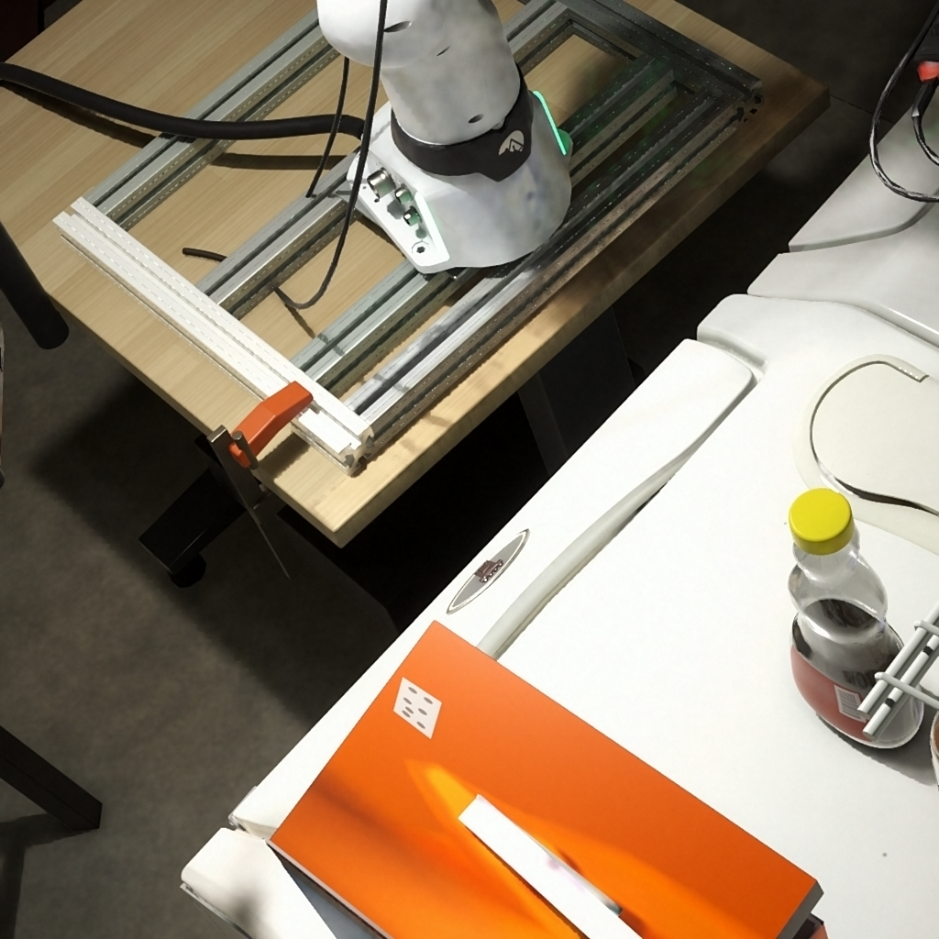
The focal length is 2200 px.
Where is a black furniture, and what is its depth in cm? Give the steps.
Position in the image: (60, 793)
Endpoints: (31, 800), (56, 768)
Span in pixels = sqrt((56 - 31)**2 + (800 - 768)**2) = 41 px
Physical span ~ 4.8 cm
Distance from the camera = focal length * physical span / span in pixels = 2200 * 4.8 / 41 = 257.6 cm
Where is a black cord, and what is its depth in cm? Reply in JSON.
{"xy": [60, 92], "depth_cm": 218.9}
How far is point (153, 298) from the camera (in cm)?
202.6
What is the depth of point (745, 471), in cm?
169.3
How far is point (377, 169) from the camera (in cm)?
197.9
